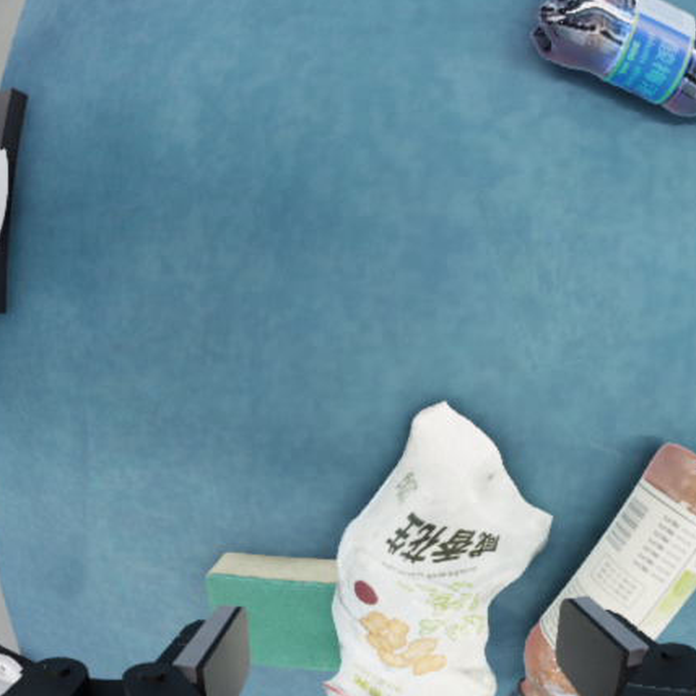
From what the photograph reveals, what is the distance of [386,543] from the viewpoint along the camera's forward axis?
0.230 meters

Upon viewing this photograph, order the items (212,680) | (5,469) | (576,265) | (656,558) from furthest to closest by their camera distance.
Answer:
(5,469), (576,265), (656,558), (212,680)

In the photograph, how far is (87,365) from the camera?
0.960 ft

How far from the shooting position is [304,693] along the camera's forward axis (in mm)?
292

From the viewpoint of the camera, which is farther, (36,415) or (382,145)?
(36,415)

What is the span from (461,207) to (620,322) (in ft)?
0.363

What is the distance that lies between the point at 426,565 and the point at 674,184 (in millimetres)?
254

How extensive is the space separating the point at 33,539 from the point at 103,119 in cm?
32.2

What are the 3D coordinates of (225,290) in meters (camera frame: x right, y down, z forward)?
(-0.071, -0.033, 0.274)

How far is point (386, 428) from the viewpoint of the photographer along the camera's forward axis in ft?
0.875

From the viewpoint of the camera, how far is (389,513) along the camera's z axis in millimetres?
244

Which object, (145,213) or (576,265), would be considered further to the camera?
(145,213)

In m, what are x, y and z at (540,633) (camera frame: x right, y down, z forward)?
(0.108, 0.163, 0.229)

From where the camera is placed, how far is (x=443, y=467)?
0.820 feet

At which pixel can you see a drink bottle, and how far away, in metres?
[687,59], 0.173 metres

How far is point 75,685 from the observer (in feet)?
0.208

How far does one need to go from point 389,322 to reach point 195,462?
0.478 feet

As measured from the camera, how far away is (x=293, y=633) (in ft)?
0.826
